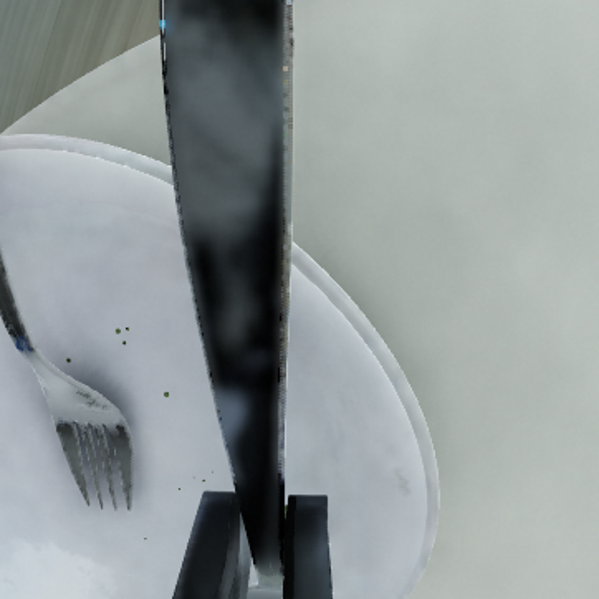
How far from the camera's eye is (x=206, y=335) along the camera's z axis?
63 millimetres

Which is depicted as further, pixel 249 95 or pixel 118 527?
pixel 118 527

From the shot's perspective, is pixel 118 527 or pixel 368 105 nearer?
pixel 368 105

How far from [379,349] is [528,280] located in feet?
0.234

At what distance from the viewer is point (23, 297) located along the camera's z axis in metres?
0.150

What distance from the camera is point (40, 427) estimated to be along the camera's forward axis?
0.170 meters

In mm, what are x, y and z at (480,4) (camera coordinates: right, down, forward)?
(49, -78, 117)

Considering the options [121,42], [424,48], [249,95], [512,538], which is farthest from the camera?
[121,42]

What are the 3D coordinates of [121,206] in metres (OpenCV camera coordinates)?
(-0.045, -0.023, 0.125)

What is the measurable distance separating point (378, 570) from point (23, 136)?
139 mm

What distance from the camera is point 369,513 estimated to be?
13.9 centimetres

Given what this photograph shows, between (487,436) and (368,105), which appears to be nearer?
(368,105)

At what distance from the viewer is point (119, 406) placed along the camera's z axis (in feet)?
0.535

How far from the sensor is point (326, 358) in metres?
0.134

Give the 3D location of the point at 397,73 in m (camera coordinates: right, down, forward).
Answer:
(0.026, -0.060, 0.127)

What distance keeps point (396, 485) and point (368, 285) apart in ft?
0.186

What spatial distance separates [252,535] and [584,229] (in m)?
0.121

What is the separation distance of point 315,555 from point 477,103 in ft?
0.379

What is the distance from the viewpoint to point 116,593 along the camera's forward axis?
0.169m

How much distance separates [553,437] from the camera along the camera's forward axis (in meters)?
0.159

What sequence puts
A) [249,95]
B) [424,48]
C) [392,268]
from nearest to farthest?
[249,95], [424,48], [392,268]

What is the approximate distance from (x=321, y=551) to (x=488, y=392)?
99 millimetres

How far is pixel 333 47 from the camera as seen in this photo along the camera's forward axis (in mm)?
126
